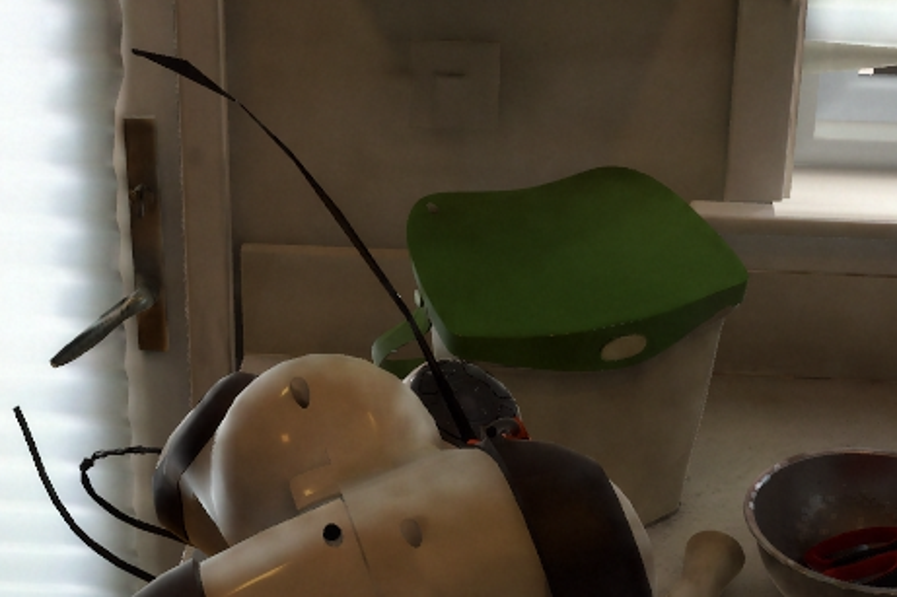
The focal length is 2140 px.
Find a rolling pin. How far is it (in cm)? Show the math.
Position in the image: (717, 555)
Endpoints: (683, 559), (733, 579)
Size in the image = sqrt((733 - 683)^2 + (579 - 559)^2) = 54 px
Physical size ≈ 4.0 cm
Depth = focal length * physical size / size in the image = 2140 * 4.0 / 54 = 158.5 cm
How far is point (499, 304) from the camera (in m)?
1.601
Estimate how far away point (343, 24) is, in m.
1.858
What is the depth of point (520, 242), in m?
1.678
